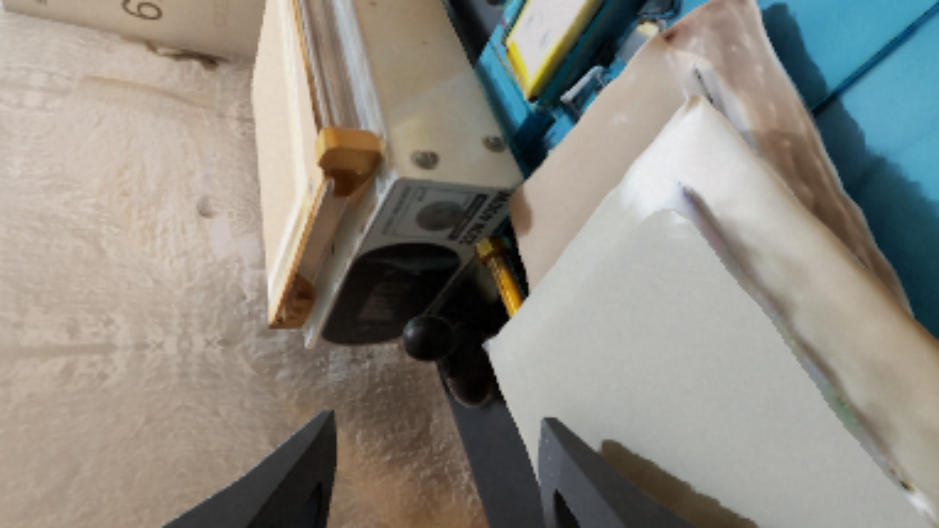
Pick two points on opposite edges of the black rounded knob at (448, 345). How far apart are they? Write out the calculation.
Actual span ≈ 4.8 cm
Edge pixels: (416, 317), (491, 384)
Apparent span = √((491 − 416)² + (384 − 317)²) = 101 px
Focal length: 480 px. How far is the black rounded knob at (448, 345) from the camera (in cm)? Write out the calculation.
Depth = focal length × actual span / apparent span = 480 × 4.8 / 101 = 22.8 cm
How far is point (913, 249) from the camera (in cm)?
10.1
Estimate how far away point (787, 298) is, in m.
0.080
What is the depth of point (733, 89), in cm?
11.5
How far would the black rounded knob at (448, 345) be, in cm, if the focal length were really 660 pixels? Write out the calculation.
Depth = focal length × actual span / apparent span = 660 × 4.8 / 101 = 31.4 cm
